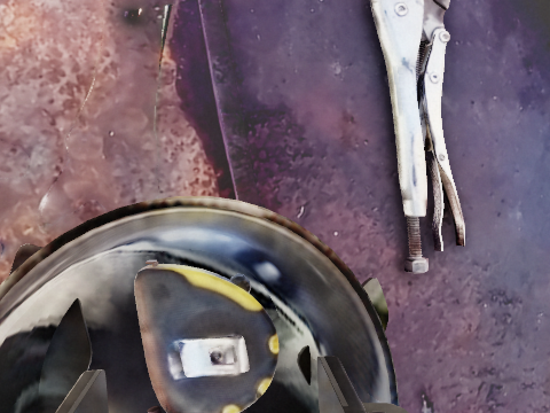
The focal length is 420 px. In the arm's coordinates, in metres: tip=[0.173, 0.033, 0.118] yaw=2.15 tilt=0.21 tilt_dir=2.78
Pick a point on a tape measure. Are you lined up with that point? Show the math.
Tape measure: pixel (213, 314)
Spot straight below the gripper: (203, 344)
Offset right in the image ≈ 0.007 m
Offset up in the image ≈ 0.012 m
Image right, in the arm's axes = (cos(yaw), sin(yaw)) = (cos(2.15), sin(2.15)) = (-0.547, 0.837)
Image up, in the arm's axes = (-sin(yaw), cos(yaw)) = (-0.837, -0.547)
Move = offset right × image right + offset up × image up = 0.007 × (-0.547, 0.837) + 0.012 × (-0.837, -0.547) = (-0.014, -0.001) m
New position = tip + move = (0.173, 0.033) + (-0.014, -0.001) = (0.159, 0.032) m
Length of the move = √((-0.014)² + (-0.001)²) = 0.014 m
Lined up (within 0.02 m)? 0.014 < 0.02, so yes
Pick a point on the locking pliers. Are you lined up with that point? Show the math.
Locking pliers: pixel (419, 51)
Spot straight below the gripper: (203, 344)
Offset right in the image ≈ 0.168 m
Offset up in the image ≈ 0.171 m
Image right, in the arm's axes = (cos(yaw), sin(yaw)) = (cos(2.15), sin(2.15)) = (-0.547, 0.837)
Image up, in the arm's axes = (-sin(yaw), cos(yaw)) = (-0.837, -0.547)
Move = offset right × image right + offset up × image up = 0.168 × (-0.547, 0.837) + 0.171 × (-0.837, -0.547) = (-0.235, 0.047) m
New position = tip + move = (0.173, 0.033) + (-0.235, 0.047) = (-0.062, 0.080) m
Length of the move = √((-0.235)² + 0.047²) = 0.240 m
Lined up (within 0.02 m)? 0.240 ≥ 0.02, so no
